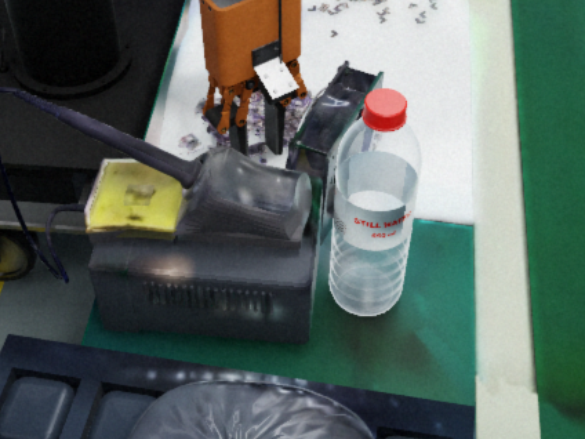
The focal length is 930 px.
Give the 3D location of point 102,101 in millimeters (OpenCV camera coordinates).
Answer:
(-290, -180, 1418)

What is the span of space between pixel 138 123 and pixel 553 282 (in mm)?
750

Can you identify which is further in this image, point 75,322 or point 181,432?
point 75,322

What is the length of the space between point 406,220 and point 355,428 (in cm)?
18.0

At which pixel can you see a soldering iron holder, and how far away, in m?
(228, 211), 0.696 m

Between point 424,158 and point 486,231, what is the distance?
107mm

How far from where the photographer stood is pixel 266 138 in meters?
0.92

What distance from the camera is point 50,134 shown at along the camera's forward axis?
1.37 m

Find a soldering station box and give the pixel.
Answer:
(210, 305)

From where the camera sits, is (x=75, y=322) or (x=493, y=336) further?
(x=75, y=322)

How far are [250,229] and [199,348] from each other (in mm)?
128

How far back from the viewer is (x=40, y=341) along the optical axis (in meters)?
0.66

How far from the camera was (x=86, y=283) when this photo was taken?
5.559ft

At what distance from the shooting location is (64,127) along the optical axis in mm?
1380

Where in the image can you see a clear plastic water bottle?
[377, 163]

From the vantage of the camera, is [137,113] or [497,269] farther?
[137,113]

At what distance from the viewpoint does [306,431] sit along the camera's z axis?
0.60 m

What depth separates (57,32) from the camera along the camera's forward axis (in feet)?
4.41

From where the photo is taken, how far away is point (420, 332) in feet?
2.61

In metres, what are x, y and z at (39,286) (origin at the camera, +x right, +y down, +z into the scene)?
(-0.460, 0.122, 1.689)
